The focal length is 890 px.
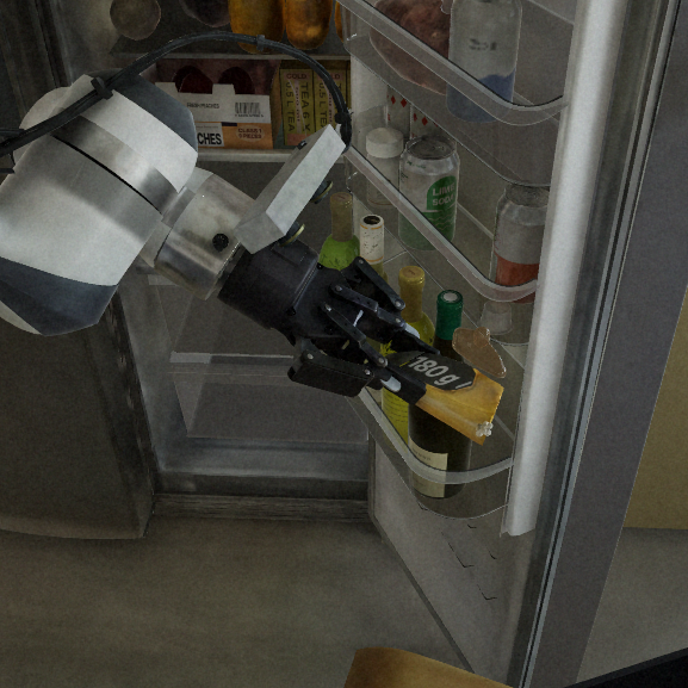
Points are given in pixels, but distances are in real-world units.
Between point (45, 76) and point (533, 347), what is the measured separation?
2.593 feet

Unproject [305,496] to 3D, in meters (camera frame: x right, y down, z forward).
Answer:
(-0.077, 0.308, 1.806)

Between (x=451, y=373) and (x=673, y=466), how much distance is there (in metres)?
1.163

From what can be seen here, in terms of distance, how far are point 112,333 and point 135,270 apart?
116mm

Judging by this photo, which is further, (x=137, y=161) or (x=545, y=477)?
(x=545, y=477)

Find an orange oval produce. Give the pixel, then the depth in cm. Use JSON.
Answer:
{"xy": [301, 12], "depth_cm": 129.2}

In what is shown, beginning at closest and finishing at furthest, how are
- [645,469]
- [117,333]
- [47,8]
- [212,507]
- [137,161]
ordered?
[137,161] → [47,8] → [117,333] → [645,469] → [212,507]

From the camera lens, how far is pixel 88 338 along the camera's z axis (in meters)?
1.435

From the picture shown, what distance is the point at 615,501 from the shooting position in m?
1.085

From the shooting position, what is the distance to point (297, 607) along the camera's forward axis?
1.704 metres

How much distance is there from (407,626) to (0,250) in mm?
1315

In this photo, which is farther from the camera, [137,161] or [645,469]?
[645,469]

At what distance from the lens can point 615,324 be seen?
0.870 metres

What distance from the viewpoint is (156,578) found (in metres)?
1.757

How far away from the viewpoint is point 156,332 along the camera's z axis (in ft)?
5.556

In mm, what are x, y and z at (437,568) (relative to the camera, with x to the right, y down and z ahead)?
(152, 366, 1459)

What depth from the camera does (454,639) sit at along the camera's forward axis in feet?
4.858

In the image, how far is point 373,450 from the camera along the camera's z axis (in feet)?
5.168
